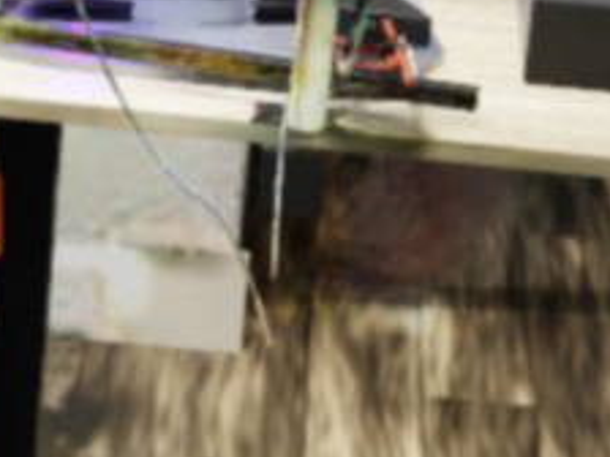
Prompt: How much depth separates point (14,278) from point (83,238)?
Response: 1.36 m

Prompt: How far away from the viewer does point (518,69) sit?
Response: 3.99 m

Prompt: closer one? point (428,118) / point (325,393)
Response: point (428,118)

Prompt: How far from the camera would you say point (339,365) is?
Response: 5.56 m

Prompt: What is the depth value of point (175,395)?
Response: 5.39 m

